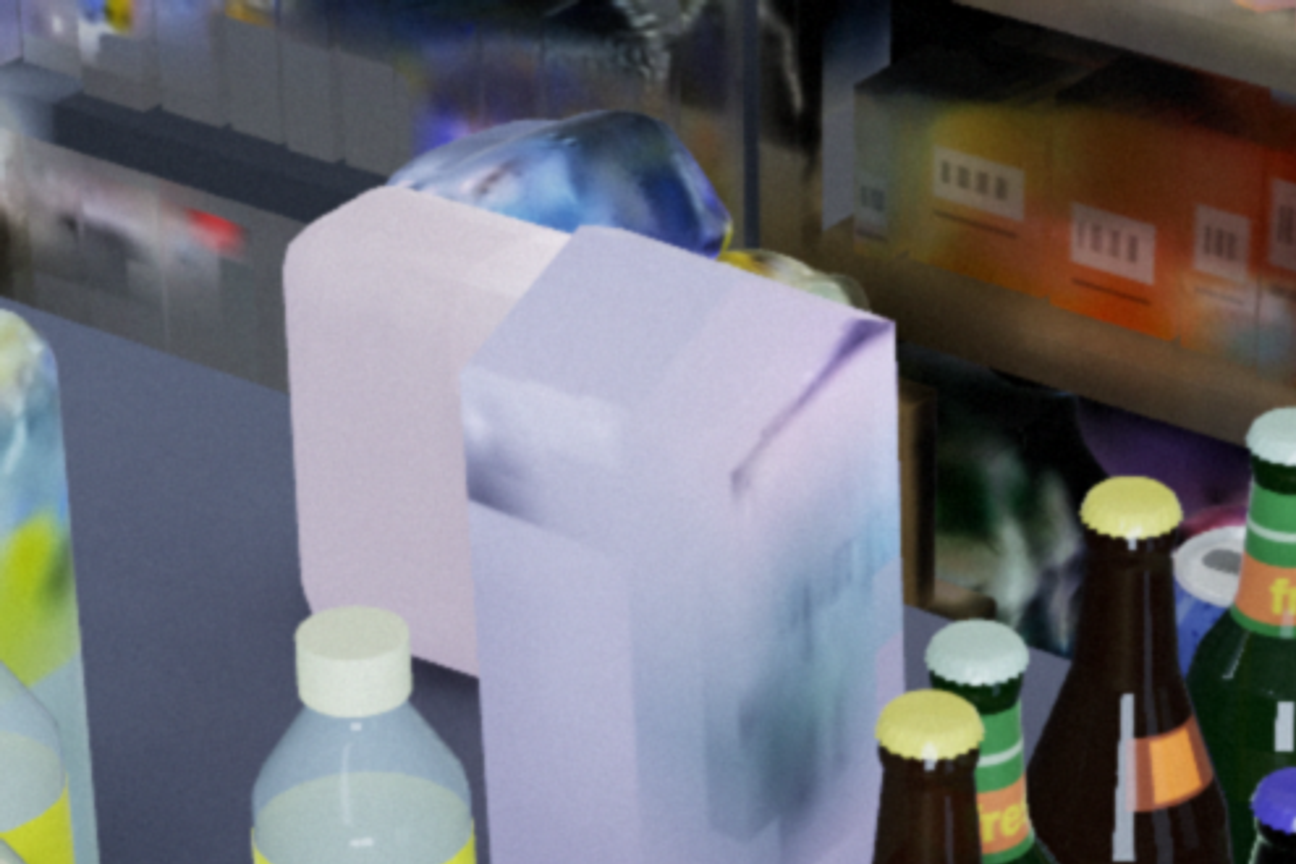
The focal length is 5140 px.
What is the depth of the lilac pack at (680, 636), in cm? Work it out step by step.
Physical size ≈ 15.0 cm
Opposite edges: (477, 642), (903, 630)
Size in the image = √((903 - 477)² + (642 - 630)²) = 426 px
Distance = focal length · physical size / size in the image = 5140 · 15.0 / 426 = 181.0 cm
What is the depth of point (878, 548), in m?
1.789
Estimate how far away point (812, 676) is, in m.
1.774
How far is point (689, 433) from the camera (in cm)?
170.7
